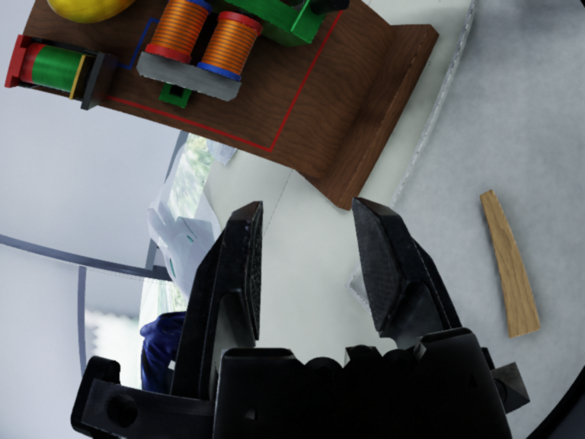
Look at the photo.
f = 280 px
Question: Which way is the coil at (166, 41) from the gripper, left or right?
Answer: left

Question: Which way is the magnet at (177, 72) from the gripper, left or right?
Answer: left

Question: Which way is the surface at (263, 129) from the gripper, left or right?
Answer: left

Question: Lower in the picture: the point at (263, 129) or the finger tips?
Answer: the finger tips

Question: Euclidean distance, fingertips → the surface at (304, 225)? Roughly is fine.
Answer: 18 centimeters

